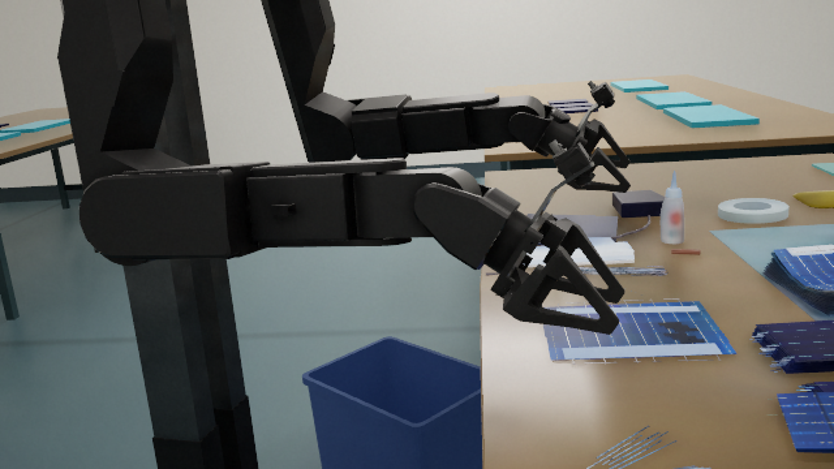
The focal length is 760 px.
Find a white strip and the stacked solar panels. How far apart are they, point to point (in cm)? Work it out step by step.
White strip: pixel (692, 349), depth: about 89.4 cm
Stacked solar panels: pixel (821, 269), depth: about 106.7 cm
Difference in the image plane: about 26.0 cm
Depth difference = 106.7 - 89.4 = 17.3 cm
Total distance = sqrt(difference in the image plane^2 + depth difference^2) = sqrt(26.0^2 + 17.3^2) = 31.2 cm
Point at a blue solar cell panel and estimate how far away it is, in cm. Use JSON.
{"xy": [624, 334], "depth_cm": 95.3}
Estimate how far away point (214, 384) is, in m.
1.170
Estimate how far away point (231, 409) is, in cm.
117.5
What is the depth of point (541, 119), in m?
1.118
